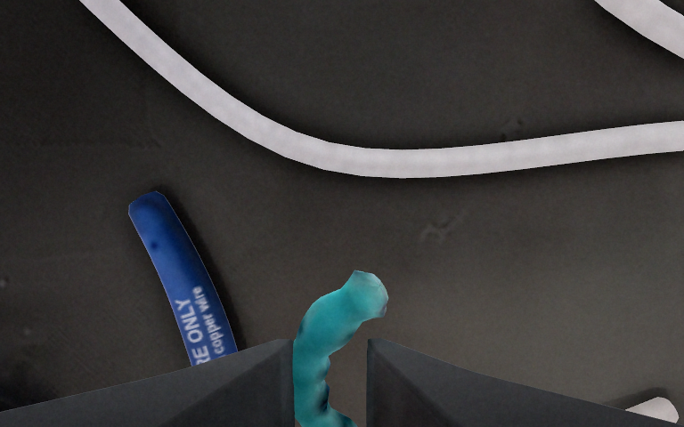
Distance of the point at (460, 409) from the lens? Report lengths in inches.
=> 1.1 inches
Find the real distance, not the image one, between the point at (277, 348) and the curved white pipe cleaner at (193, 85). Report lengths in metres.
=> 0.082 metres
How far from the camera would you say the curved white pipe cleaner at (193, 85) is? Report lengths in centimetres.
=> 12.3 centimetres
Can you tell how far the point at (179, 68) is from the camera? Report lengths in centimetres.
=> 12.2 centimetres
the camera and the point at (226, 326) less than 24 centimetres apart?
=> Yes
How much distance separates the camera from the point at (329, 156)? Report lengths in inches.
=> 4.9 inches
